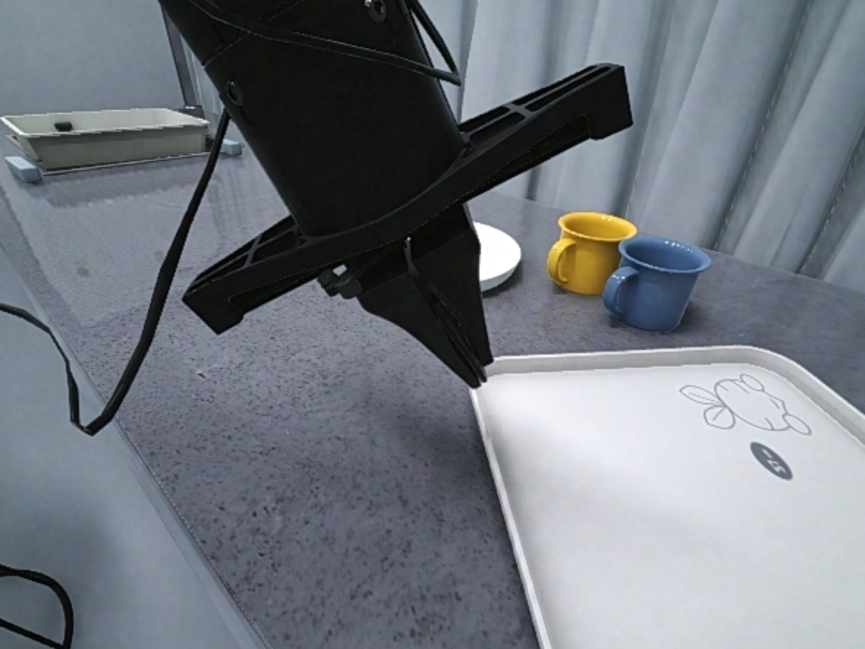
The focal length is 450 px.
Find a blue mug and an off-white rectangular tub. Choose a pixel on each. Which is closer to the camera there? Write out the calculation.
Blue mug: at (669, 279), depth ≈ 37.4 cm
Off-white rectangular tub: at (98, 144), depth ≈ 81.7 cm
Comparison: 37.4 < 81.7
Answer: blue mug
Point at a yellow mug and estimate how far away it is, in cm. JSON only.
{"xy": [584, 239], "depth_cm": 42.9}
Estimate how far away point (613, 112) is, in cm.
13.6
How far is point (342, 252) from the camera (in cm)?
13.5
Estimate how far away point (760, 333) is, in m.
0.408
